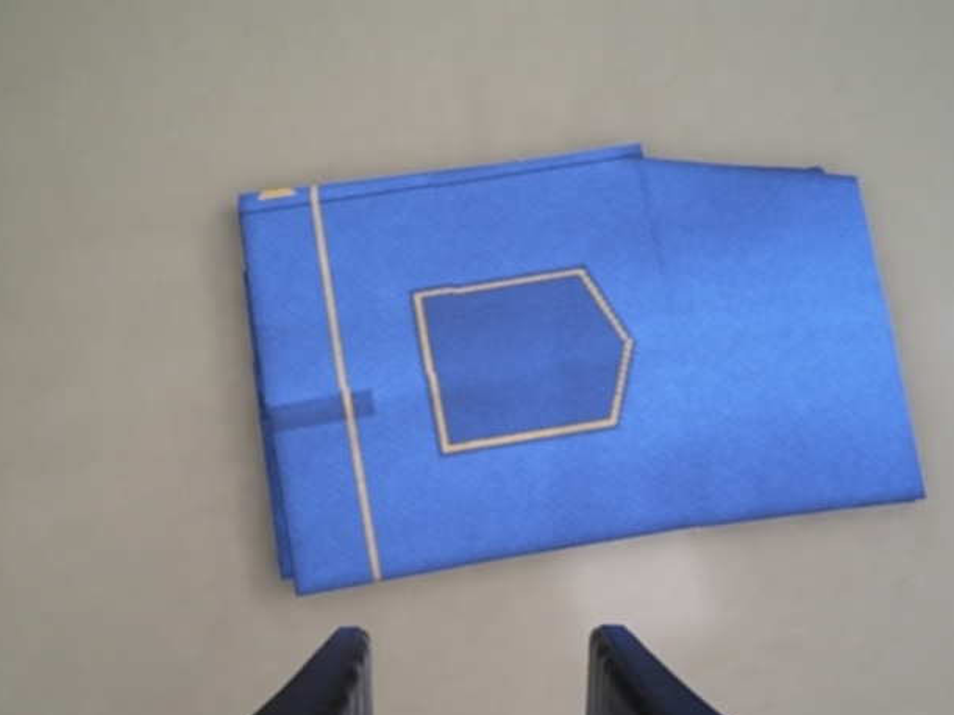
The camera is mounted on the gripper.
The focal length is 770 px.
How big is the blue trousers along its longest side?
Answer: 0.245 metres
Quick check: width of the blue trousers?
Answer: 0.152 metres
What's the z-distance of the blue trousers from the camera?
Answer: 0.295 metres
